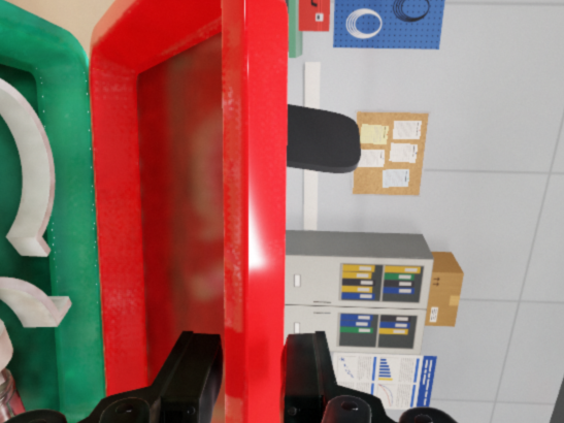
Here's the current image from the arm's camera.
how far away is point [232, 31] from the camera in this shot
I need it in mm.
132 millimetres
From this vantage point, how far off is the white pipe clamp seen at [42, 194] in mm?
317 millimetres
How far into the scene is point [152, 271], counting from the camera in mm?
337 millimetres
